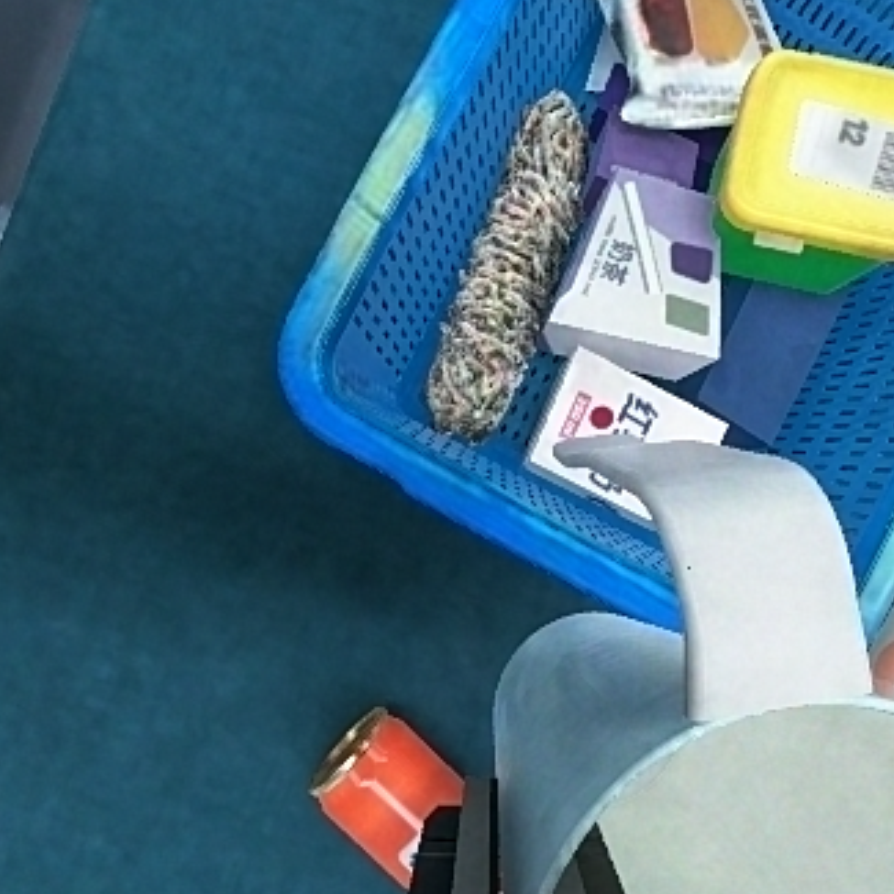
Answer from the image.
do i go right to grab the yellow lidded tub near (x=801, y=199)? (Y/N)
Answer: Y
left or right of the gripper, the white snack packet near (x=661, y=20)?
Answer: Right
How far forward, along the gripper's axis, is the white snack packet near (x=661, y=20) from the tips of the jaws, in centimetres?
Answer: 15.9 cm
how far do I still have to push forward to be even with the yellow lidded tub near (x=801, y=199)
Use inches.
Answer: 4.6 in
